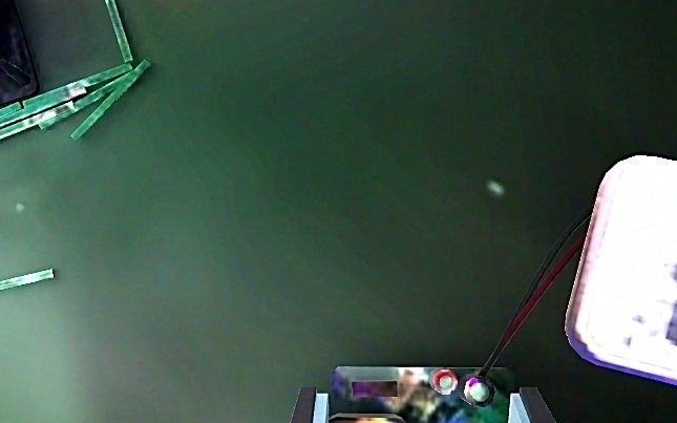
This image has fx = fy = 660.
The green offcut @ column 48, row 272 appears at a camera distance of 8.7 inches.
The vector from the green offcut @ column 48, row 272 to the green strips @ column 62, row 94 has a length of 2.4 inches.
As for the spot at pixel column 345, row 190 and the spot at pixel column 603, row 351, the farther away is the spot at pixel column 345, row 190.
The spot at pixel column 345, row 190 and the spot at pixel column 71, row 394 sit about 4.4 inches from each other.
